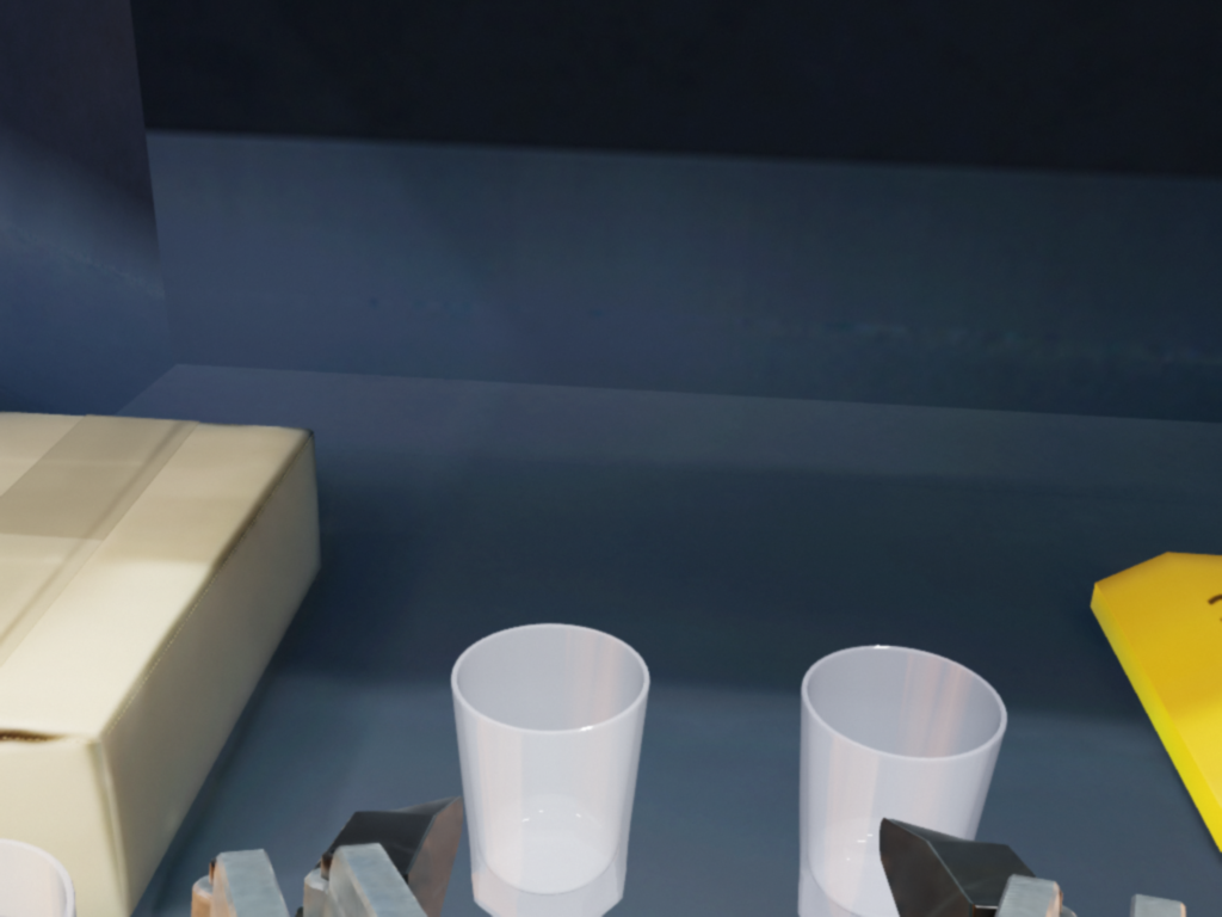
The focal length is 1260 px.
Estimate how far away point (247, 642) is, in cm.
42.4
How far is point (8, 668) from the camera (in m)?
0.34
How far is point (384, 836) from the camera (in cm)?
17.7
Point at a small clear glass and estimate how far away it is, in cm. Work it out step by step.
Location: (517, 759)
Edges: (460, 770), (638, 770)
Apparent span = 638 − 460 = 178 px
True span ≈ 4.6 cm
Distance from the camera = focal length × true span ÷ apparent span = 1260 × 4.6 ÷ 178 = 32.6 cm
